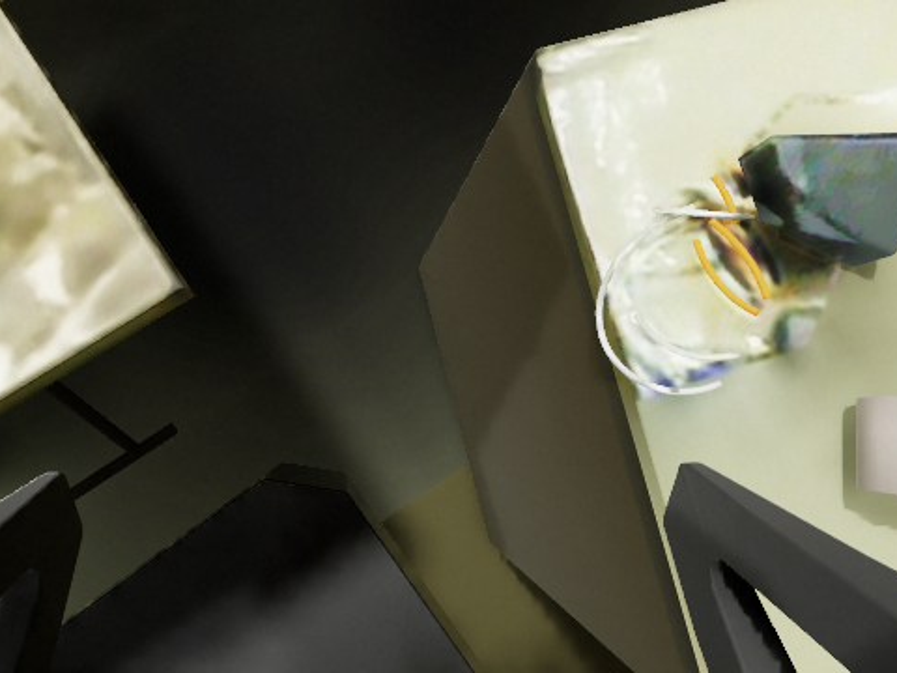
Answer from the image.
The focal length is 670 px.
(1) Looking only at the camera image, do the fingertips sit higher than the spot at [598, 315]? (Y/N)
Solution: N.
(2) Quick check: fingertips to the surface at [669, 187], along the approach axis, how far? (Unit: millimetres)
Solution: I'd say 282 millimetres.
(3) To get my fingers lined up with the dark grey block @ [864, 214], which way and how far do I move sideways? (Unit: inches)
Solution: Roughly 10.2 inches to the right.
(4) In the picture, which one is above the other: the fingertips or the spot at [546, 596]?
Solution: In the picture, the fingertips are above the spot at [546, 596].
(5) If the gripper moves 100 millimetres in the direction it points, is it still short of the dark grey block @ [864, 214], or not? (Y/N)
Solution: Y.
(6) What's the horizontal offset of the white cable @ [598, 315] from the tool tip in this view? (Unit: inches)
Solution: That's 5.1 inches to the right.
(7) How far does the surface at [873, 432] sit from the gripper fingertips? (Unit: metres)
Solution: Around 0.330 metres to the surface at [873, 432].
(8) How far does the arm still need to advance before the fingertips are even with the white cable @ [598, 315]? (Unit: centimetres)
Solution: That'd be 23.5 centimetres.
